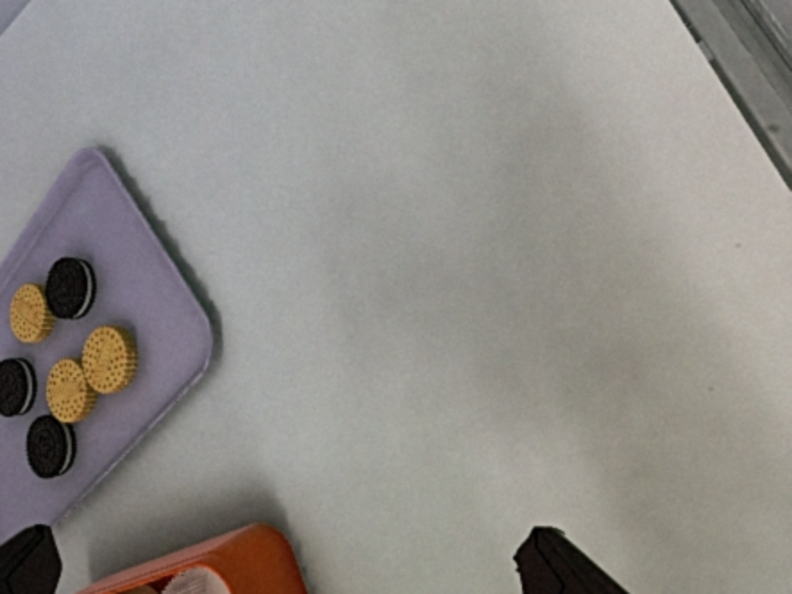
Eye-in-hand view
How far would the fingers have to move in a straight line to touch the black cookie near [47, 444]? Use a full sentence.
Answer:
The Euclidean distance from the gripper fingertips to the black cookie near [47, 444] is 339mm.
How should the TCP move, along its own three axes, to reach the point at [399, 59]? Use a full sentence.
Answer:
In the tool frame, the point at [399, 59] is offset from the fingertips by 50mm to the right, 102mm up and 224mm forward.
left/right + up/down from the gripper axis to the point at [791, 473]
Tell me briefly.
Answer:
Go 184mm to the right and 45mm down.
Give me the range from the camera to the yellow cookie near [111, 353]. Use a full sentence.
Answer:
In camera coordinates, the yellow cookie near [111, 353] has a depth of 323mm.
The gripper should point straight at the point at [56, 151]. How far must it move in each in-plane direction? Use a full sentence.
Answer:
The alignment correction needed for the point at [56, 151] in the end effector's frame is 224mm to the left and 39mm up.
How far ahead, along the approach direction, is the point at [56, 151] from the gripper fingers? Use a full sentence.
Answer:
The point at [56, 151] lies ahead of the gripper tips, along the gripper axis, by 354mm.
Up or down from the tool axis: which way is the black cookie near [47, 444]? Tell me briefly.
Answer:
You'd move down.
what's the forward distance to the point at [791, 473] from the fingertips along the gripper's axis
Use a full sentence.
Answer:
Depth-wise, along the approach, the point at [791, 473] lies in front of the fingers by 59mm.
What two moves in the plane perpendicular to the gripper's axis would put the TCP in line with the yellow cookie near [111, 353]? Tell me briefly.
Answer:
Shift 147mm to the left and 83mm down.
